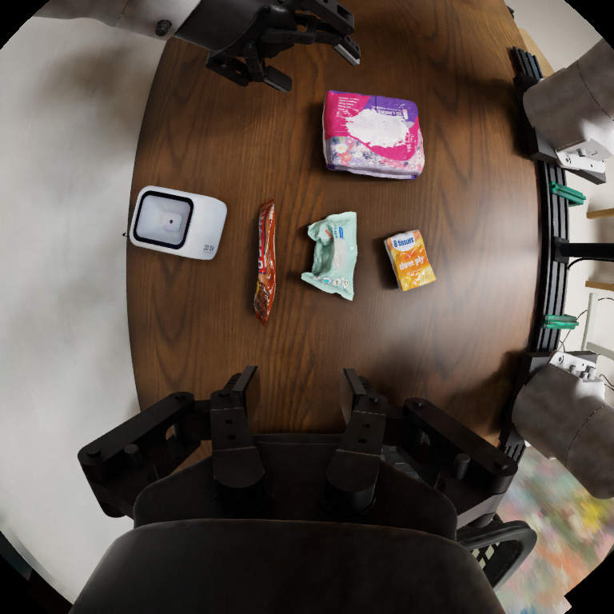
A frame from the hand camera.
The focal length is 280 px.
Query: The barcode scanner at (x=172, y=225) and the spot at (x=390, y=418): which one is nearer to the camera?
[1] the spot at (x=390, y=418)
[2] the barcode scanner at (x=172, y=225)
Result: 1
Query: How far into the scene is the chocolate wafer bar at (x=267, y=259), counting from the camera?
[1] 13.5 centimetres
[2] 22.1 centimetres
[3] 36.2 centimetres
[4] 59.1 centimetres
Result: 3
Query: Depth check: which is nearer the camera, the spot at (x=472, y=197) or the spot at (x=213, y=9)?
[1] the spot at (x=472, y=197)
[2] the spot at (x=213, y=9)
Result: 2
